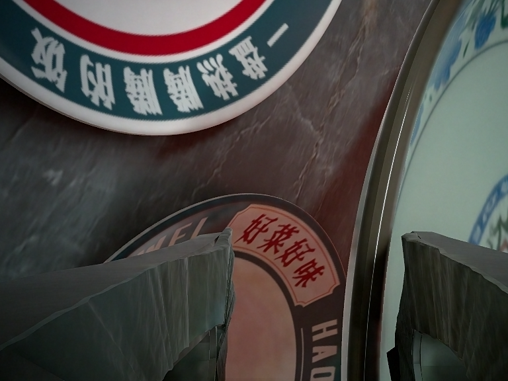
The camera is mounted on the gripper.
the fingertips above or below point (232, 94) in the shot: below
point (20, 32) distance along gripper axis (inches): 3.2
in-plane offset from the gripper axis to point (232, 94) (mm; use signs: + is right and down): -25, 10
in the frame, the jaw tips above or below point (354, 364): above
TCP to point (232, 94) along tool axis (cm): 13.1
